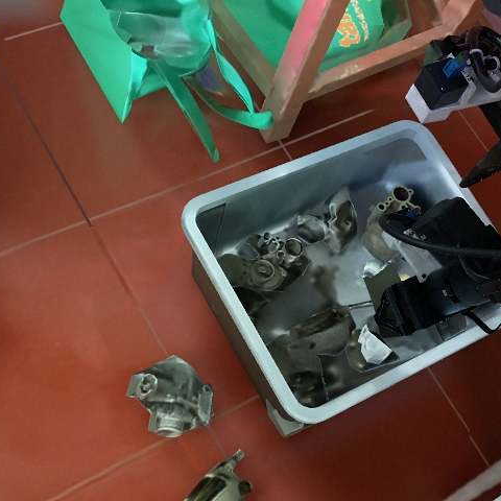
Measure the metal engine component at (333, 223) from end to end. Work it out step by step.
Physical size ≈ 8.1 cm
Endpoints: (306, 242), (354, 210)
Apparent size = √((354 - 306)² + (242 - 210)²) = 58 px
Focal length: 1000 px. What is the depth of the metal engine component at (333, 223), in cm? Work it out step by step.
Distance from the camera = focal length × physical size / apparent size = 1000 × 8.1 / 58 = 139.7 cm
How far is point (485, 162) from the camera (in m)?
0.88
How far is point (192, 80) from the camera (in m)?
1.40
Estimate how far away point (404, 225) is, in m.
1.24
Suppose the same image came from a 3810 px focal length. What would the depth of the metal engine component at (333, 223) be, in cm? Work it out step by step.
Distance from the camera = focal length × physical size / apparent size = 3810 × 8.1 / 58 = 532.1 cm
